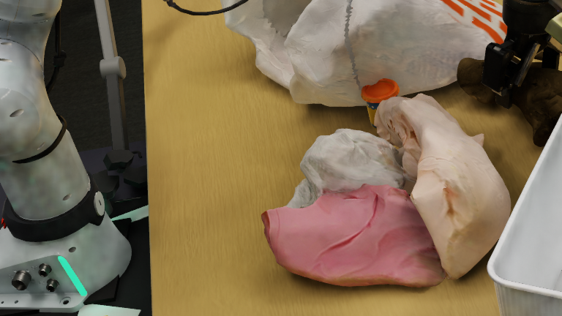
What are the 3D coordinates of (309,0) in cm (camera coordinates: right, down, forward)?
(4.5, -25.2, 156.2)

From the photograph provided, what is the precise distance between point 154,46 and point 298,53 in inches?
18.20

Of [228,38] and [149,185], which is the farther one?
[228,38]

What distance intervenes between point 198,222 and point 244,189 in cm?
8.0

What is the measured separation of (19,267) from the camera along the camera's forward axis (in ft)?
4.449

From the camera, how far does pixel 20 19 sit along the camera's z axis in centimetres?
115.1

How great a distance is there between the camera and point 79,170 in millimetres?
1313

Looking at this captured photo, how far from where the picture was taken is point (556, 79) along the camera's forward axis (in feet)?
4.095

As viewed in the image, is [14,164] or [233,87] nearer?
[14,164]

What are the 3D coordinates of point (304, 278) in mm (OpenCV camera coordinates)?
(28, 141, 1142)

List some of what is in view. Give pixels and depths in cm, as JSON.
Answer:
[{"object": "pink cloth", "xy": [365, 232], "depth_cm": 109.4}]

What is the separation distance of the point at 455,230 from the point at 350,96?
0.340 m

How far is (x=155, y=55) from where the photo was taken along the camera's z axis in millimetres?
1657

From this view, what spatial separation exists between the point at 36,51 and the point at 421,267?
1.809 feet

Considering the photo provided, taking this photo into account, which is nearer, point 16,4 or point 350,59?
point 16,4

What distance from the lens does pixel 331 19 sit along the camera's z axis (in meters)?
1.292

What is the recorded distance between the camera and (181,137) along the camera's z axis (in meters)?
1.437

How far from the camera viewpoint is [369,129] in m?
1.347
